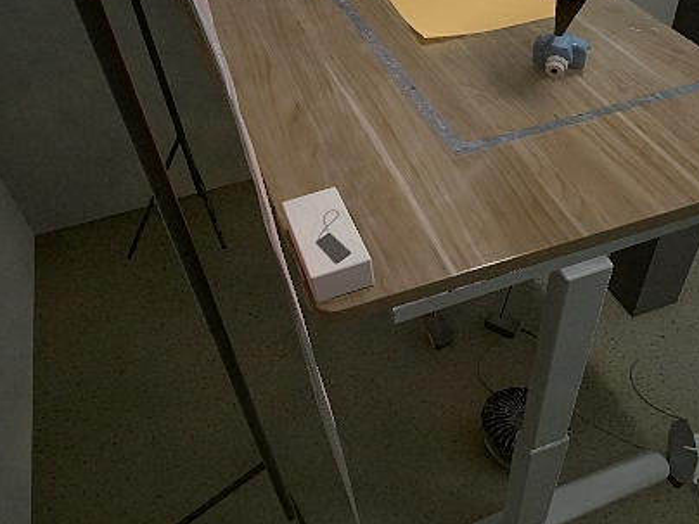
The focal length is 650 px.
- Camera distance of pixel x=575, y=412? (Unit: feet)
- 5.2 feet
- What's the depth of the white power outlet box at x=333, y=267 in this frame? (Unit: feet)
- 2.4 feet
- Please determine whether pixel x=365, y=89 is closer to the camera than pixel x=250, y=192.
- Yep
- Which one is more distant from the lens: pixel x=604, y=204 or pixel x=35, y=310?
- Pixel x=35, y=310
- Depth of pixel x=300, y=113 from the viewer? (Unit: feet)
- 3.4 feet
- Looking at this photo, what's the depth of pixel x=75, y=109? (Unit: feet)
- 6.6 feet
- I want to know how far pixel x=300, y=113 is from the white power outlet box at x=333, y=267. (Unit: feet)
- 1.3 feet
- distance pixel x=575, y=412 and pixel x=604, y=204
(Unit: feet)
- 3.0 feet
